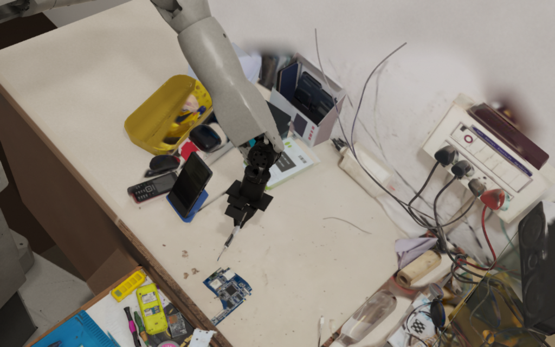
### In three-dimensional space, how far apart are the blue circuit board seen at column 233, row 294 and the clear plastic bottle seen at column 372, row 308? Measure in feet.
1.1 feet

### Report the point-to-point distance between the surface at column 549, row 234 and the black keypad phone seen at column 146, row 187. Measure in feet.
3.1 feet

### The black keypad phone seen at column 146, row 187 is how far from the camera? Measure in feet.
4.5 feet

